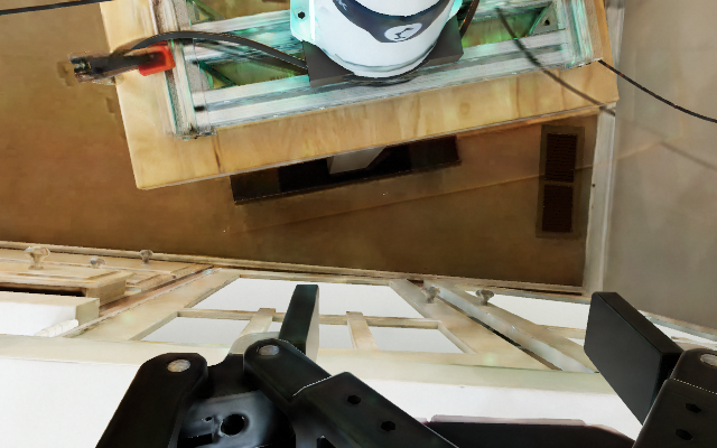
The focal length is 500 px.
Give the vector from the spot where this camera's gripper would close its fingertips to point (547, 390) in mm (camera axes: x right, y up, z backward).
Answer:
(118, -104, -223)

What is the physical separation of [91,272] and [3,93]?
3.170 feet

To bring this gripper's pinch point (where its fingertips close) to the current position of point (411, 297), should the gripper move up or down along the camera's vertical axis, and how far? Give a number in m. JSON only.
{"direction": "down", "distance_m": 0.120}

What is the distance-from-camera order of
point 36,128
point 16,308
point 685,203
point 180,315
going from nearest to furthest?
point 16,308 < point 180,315 < point 685,203 < point 36,128

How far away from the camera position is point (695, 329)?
0.957 meters

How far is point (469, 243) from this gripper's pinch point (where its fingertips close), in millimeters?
1346

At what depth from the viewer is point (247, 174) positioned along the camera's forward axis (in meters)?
1.344

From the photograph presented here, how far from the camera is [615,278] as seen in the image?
4.527 ft

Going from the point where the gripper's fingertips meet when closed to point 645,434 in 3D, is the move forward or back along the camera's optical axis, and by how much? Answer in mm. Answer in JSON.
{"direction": "back", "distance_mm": 89}

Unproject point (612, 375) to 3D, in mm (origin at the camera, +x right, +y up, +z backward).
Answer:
(71, -43, -142)

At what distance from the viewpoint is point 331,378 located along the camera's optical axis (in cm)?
9.6

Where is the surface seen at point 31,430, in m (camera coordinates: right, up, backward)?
(-0.236, -0.150, -0.364)

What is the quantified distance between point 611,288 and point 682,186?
0.358 m

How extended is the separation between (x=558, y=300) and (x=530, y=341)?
0.715 m

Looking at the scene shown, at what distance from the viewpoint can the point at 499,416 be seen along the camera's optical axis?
1.278ft

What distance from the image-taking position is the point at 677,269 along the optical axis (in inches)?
45.47

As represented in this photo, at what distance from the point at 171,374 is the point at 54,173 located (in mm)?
1535

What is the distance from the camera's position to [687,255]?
1128 mm

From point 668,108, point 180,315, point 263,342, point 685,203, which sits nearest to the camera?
point 263,342

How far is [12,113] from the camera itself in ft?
4.564

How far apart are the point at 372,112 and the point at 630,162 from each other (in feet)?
3.400

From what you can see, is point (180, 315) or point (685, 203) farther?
point (685, 203)

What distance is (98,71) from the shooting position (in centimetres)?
52.3

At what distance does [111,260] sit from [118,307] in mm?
524

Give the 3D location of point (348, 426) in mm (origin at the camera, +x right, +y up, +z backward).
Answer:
(-2, -33, -83)

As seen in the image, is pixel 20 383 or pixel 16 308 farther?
pixel 16 308

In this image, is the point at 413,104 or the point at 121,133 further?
the point at 121,133
